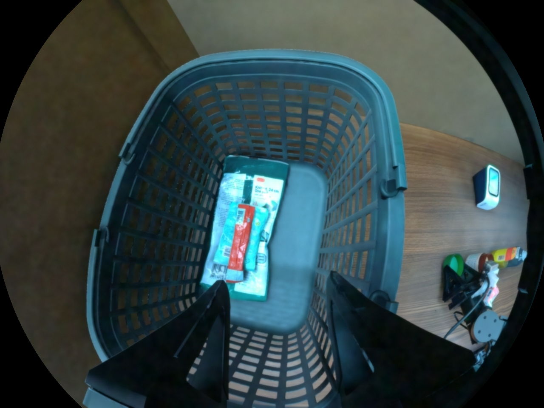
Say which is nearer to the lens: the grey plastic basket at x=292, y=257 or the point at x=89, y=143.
the point at x=89, y=143
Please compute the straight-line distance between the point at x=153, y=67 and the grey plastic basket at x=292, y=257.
43.7 cm
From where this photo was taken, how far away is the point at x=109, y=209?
16.0 cm
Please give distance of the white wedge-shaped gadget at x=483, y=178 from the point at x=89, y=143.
88.8 cm
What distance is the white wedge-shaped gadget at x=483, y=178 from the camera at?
31.9 cm
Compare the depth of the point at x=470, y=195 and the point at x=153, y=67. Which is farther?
the point at x=470, y=195
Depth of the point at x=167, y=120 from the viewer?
22.1 cm
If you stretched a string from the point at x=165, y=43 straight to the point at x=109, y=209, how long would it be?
30.2 cm
